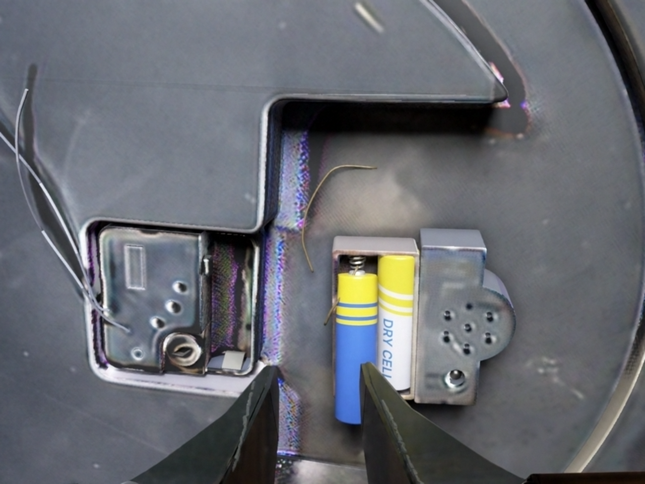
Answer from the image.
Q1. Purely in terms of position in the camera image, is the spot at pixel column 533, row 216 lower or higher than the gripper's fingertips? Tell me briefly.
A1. In the camera image, the spot at pixel column 533, row 216 appears higher than the gripper's fingertips.

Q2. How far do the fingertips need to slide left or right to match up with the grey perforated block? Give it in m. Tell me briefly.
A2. Approximately 0.045m to the right.

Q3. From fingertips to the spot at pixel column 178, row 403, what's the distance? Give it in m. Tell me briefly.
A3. The spot at pixel column 178, row 403 is 0.081m away.

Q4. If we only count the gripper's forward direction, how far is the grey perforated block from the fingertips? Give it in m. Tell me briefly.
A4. 0.034m or so.

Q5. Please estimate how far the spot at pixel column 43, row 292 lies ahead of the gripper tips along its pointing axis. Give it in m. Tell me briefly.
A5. 0.046m more.

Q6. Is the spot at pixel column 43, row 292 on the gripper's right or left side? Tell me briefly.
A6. Going by the photo, left.

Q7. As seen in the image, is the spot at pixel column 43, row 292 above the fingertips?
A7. Yes.

